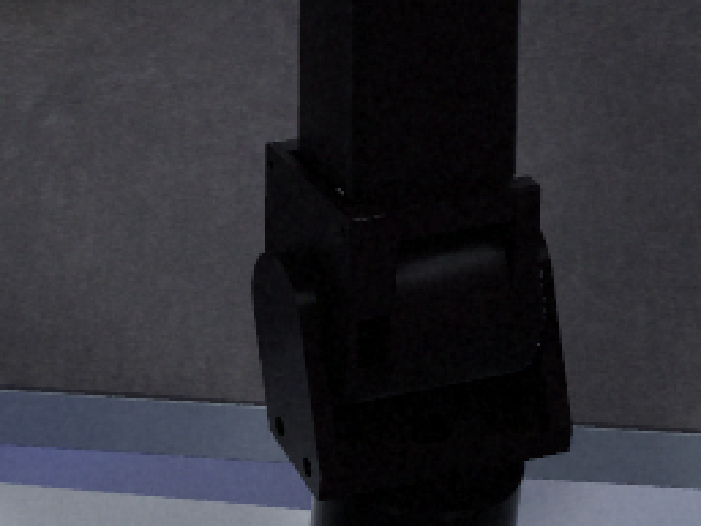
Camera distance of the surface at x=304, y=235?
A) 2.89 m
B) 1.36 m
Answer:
B
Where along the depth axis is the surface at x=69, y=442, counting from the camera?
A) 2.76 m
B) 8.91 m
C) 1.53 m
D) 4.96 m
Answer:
C
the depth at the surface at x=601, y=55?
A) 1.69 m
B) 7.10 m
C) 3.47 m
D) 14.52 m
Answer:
A
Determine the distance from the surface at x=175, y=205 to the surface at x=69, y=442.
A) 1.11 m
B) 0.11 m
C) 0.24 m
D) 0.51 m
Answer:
B
